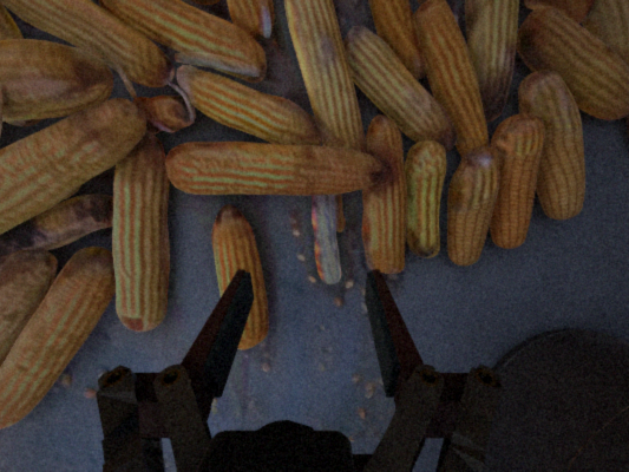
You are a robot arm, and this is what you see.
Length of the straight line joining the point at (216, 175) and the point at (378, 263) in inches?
7.3
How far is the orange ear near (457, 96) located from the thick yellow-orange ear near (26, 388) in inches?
20.5
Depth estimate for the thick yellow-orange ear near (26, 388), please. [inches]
10.3
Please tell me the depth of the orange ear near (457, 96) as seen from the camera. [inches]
11.0
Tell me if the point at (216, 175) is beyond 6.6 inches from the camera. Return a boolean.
true
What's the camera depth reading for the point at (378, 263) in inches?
11.0
